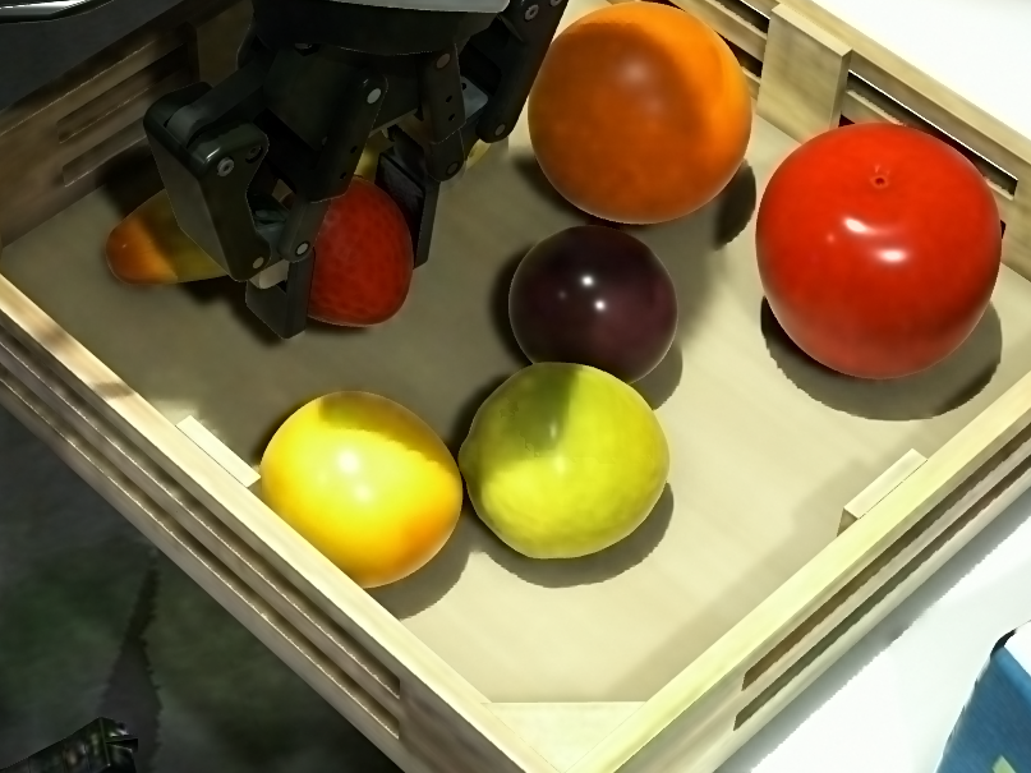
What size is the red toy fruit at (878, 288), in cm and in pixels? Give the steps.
Real span ≈ 7.8 cm
Edges: (878, 122), (878, 379)
Span in pixels = 379 - 122 = 257 px
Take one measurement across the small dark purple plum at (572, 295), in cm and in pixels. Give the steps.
Real span ≈ 5.2 cm
Edges: (511, 282), (678, 318)
Span in pixels = √((678 - 511)² + (318 - 282)²) = 171 px
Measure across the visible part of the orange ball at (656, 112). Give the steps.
Real span ≈ 7.1 cm
Edges: (527, 112), (752, 112)
Span in pixels = 752 - 527 = 225 px
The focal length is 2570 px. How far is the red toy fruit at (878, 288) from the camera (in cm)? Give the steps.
Distance from the camera = focal length × real span / span in pixels = 2570 × 7.8 / 257 = 78.0 cm
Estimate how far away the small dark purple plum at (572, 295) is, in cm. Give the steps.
Distance from the camera = focal length × real span / span in pixels = 2570 × 5.2 / 171 = 78.2 cm
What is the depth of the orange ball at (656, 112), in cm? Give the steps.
Distance from the camera = focal length × real span / span in pixels = 2570 × 7.1 / 225 = 81.1 cm
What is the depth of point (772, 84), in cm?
87.2
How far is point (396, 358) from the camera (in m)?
0.812
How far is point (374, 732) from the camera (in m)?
0.718
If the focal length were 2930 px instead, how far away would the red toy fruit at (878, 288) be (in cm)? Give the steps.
Distance from the camera = focal length × real span / span in pixels = 2930 × 7.8 / 257 = 88.9 cm
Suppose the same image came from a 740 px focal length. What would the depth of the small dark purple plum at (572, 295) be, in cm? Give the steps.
Distance from the camera = focal length × real span / span in pixels = 740 × 5.2 / 171 = 22.5 cm
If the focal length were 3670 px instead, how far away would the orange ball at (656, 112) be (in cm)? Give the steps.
Distance from the camera = focal length × real span / span in pixels = 3670 × 7.1 / 225 = 115.8 cm
